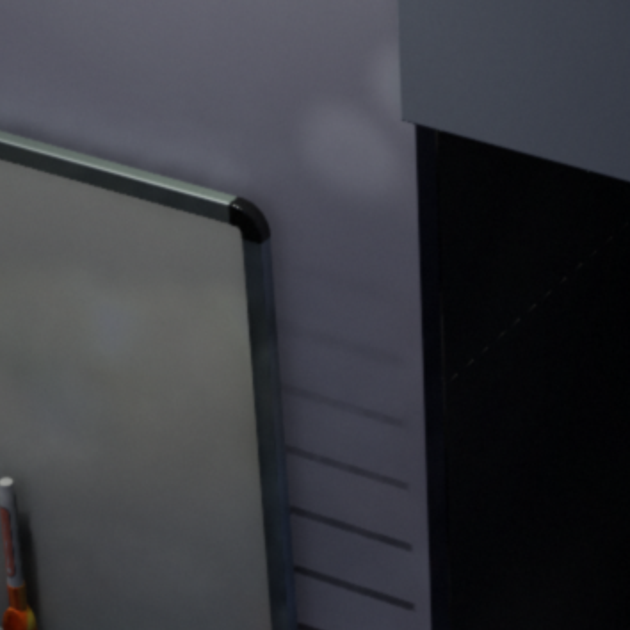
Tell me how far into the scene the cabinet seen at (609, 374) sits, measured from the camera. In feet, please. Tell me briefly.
Maybe 8 feet.
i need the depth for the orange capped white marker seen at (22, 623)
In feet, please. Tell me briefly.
The camera is 8 feet from the orange capped white marker seen at (22, 623).
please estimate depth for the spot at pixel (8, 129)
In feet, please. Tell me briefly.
About 8 feet.
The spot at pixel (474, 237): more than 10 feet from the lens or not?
no
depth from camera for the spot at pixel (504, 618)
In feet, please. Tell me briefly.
Roughly 8 feet from the viewpoint.
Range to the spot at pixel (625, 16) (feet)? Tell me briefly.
Its depth is about 7 feet.
